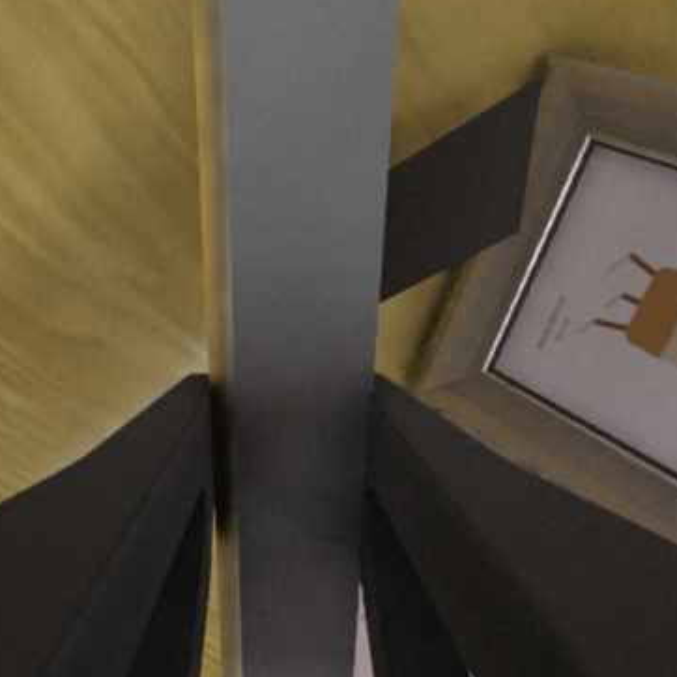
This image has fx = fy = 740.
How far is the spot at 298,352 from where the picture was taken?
About 7.7 cm
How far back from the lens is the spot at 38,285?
About 24.9 cm
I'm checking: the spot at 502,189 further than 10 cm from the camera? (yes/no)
Yes
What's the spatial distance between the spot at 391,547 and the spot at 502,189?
About 16.2 cm
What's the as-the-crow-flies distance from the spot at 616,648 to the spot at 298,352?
About 4.8 cm
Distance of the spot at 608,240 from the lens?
About 27.6 cm
